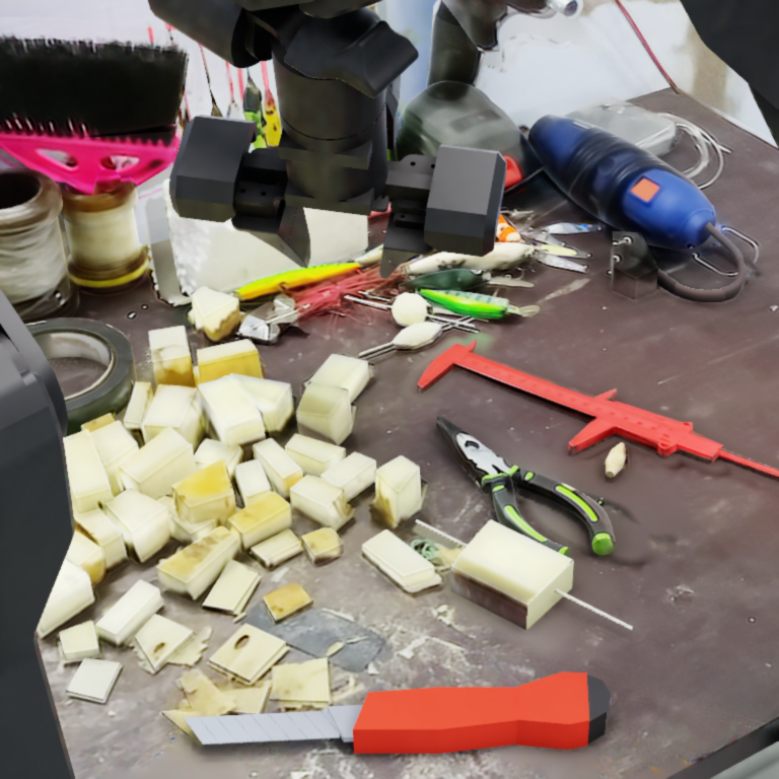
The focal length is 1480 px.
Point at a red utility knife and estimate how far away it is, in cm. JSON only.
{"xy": [477, 712], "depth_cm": 74.4}
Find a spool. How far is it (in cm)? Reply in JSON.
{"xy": [101, 240], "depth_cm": 109.0}
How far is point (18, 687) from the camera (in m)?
0.380
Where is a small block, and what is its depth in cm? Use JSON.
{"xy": [189, 582], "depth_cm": 83.7}
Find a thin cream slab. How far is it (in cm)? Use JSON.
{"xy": [230, 580], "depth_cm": 85.2}
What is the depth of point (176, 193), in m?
0.832
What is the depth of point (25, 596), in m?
0.366
